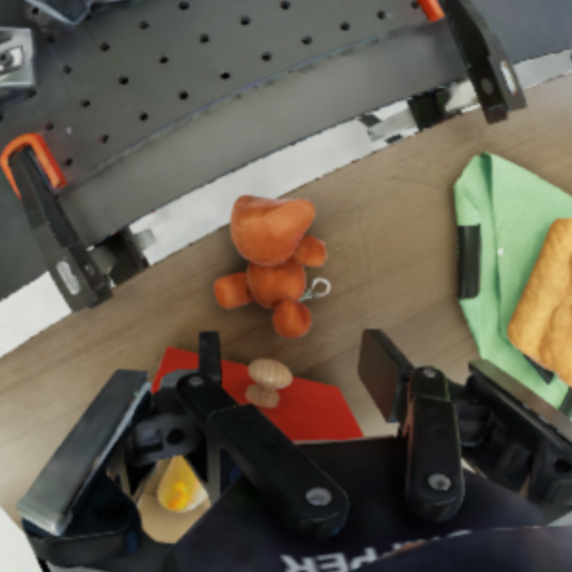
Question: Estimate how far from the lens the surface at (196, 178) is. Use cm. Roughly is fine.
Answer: 24 cm

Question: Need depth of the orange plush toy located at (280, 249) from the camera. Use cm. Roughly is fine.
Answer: 22 cm

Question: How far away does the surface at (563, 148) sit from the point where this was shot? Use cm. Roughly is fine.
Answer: 27 cm

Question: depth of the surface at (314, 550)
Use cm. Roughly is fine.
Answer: 7 cm

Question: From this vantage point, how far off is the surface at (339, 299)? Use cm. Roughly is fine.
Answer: 27 cm

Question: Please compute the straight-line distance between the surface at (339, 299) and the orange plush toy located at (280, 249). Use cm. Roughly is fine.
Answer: 7 cm

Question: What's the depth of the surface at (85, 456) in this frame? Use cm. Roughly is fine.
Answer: 8 cm

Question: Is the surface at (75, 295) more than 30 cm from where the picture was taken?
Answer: no

